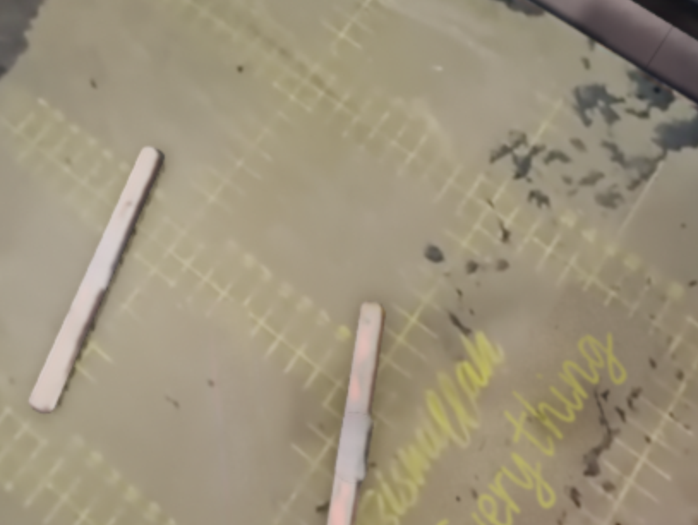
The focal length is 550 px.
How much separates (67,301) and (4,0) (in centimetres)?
15.6

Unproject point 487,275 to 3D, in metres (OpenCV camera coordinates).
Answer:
(0.058, 0.004, 0.263)

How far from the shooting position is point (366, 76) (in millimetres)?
265

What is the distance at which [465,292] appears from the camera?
26.0 cm

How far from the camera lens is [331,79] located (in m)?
0.262

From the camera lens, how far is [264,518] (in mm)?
232

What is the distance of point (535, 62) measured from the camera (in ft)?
0.927

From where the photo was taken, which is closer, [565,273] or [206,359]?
[206,359]

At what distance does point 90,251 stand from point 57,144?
54 mm

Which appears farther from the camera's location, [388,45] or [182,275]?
[388,45]

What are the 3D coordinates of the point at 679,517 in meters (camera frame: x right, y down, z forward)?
(0.127, 0.099, 0.265)

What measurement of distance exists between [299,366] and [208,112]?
0.404ft

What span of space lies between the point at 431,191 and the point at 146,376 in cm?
15.2

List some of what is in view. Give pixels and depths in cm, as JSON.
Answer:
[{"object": "white wooden slat", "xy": [131, 194], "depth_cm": 23.4}]

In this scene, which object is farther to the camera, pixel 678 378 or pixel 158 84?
pixel 678 378

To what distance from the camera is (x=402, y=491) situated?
244 mm

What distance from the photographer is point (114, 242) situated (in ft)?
0.754

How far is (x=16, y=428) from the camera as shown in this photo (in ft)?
0.709
